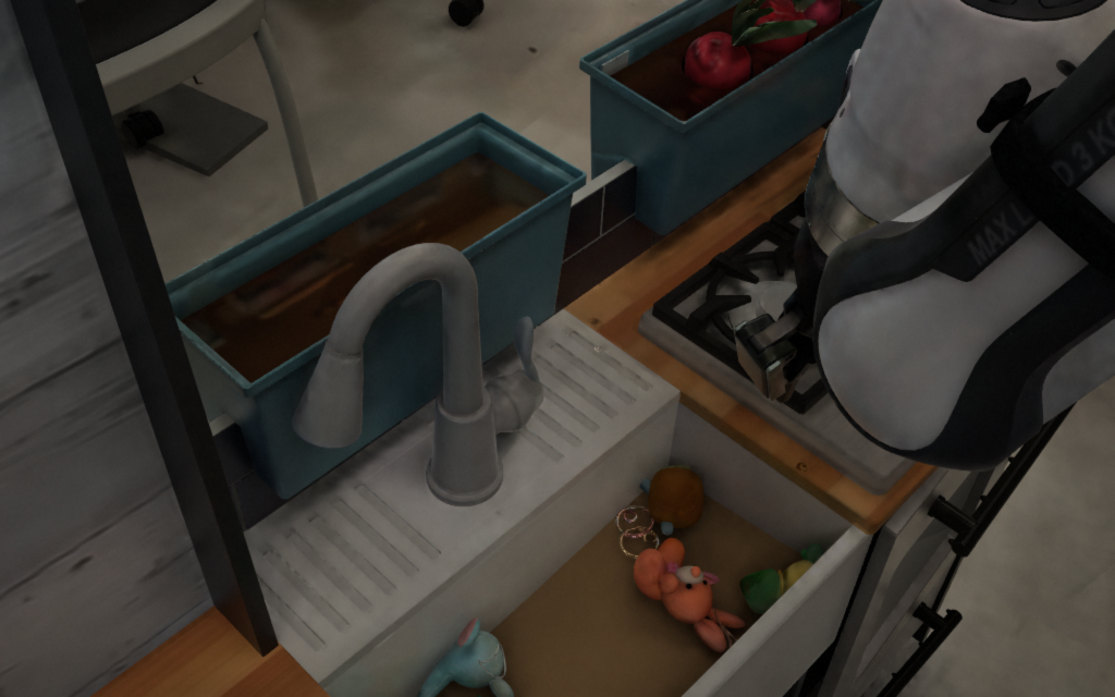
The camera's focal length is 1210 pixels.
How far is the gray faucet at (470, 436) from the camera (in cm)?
78.3
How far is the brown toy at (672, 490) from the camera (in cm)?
88.3
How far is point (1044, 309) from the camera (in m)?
0.367
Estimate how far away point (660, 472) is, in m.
0.885
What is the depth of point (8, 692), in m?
0.631
